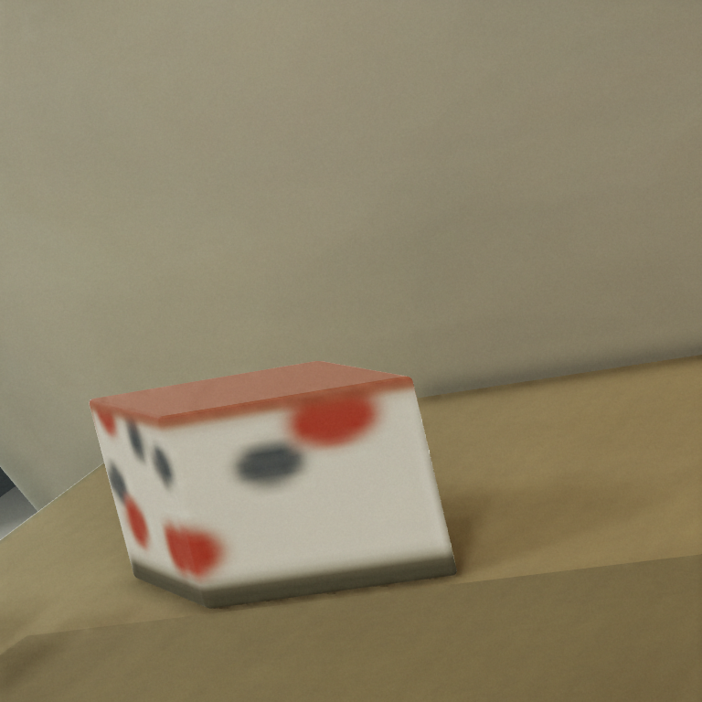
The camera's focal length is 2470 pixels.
Question: Estimate the camera's range to pixel (491, 611).
Answer: Approximately 570 mm.

Question: what is distance of pixel (174, 589) to the camera
Answer: Approximately 660 mm.

Question: Compute the depth difference, pixel (510, 415) minus pixel (380, 590).
Answer: Approximately 148 mm.

Question: Is pixel (521, 406) or pixel (599, 595) the nearer one?
Answer: Pixel (599, 595).

Question: How long would a straight line from pixel (155, 558) to pixel (174, 589) be?
Answer: Approximately 11 mm.

Question: Estimate depth: pixel (155, 558).
Answer: Approximately 666 mm.

